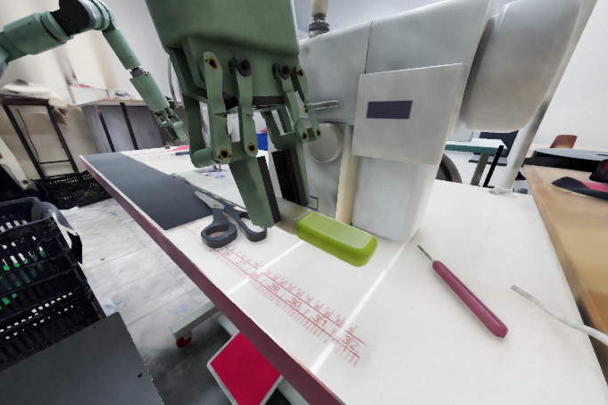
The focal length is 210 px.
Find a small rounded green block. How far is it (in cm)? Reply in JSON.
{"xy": [328, 235], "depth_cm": 14.3}
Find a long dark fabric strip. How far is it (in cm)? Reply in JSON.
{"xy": [184, 208], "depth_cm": 34.1}
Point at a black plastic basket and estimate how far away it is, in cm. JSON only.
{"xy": [61, 260], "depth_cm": 77.6}
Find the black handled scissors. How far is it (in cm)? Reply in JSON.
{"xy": [223, 239], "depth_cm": 24.3}
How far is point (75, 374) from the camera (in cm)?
50.7
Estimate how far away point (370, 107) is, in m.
0.193
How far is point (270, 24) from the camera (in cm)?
13.0
